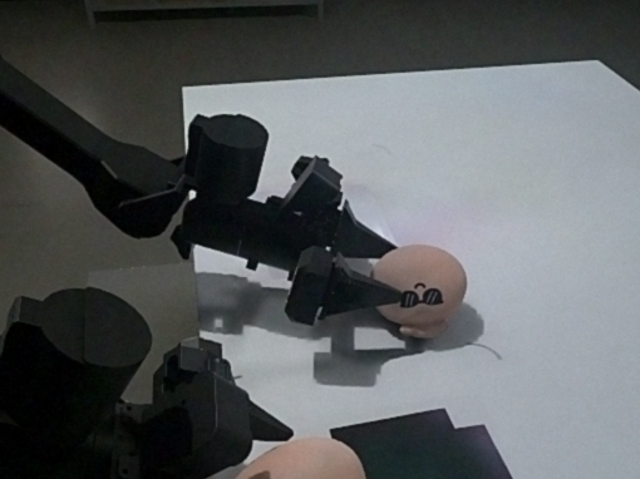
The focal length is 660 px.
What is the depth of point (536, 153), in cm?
96.1
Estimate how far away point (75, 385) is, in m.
0.315
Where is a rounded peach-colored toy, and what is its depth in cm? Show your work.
Pixel: (431, 270)
Opposite edges: (418, 244), (418, 337)
Size in pixels = 337 - 244 = 93 px
Physical size ≈ 8.9 cm
Distance = focal length × physical size / size in pixels = 660 × 8.9 / 93 = 63.2 cm
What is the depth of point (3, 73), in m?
0.573
